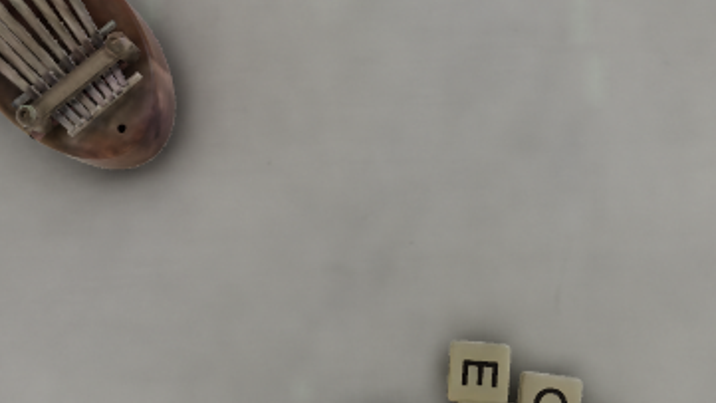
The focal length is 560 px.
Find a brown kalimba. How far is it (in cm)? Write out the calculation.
Position in the image: (68, 14)
Edges: (17, 126), (134, 9)
Span in pixels = √((134 - 17)² + (126 - 9)²) = 165 px
Physical span ≈ 5.1 cm
Distance from the camera = focal length × physical span / span in pixels = 560 × 5.1 / 165 = 17.3 cm
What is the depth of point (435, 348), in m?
0.183
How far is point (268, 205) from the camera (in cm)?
18.8
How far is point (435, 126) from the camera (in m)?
0.188
